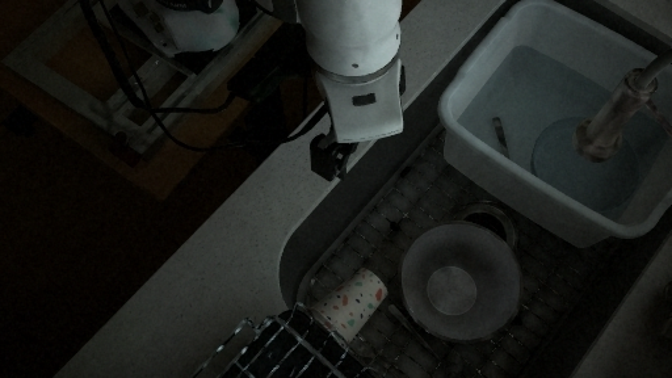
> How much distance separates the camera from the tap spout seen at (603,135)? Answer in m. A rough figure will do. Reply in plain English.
That's 0.67 meters.
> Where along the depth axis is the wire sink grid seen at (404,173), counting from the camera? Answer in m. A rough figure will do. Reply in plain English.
I'd estimate 1.12 meters.
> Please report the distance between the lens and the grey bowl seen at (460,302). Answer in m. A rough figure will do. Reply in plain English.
Looks like 1.03 meters.
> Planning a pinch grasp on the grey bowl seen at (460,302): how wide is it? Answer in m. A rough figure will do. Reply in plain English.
0.20 meters, roughly.
